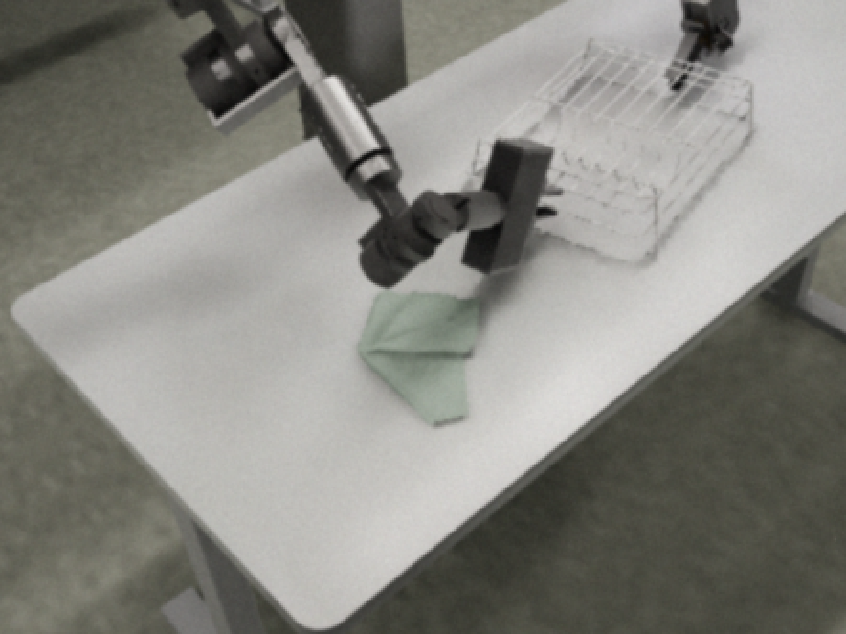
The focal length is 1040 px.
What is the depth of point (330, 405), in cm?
125.0
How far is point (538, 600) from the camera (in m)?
1.885
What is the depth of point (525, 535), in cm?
198.8
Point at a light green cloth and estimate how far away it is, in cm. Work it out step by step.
Location: (414, 349)
Opposite edges: (358, 350), (464, 361)
Size in the image = sqrt((464 - 358)**2 + (361 - 350)**2) = 107 px
Real size ~ 13.4 cm
Depth = focal length * real size / size in the image = 1040 * 13.4 / 107 = 130.2 cm
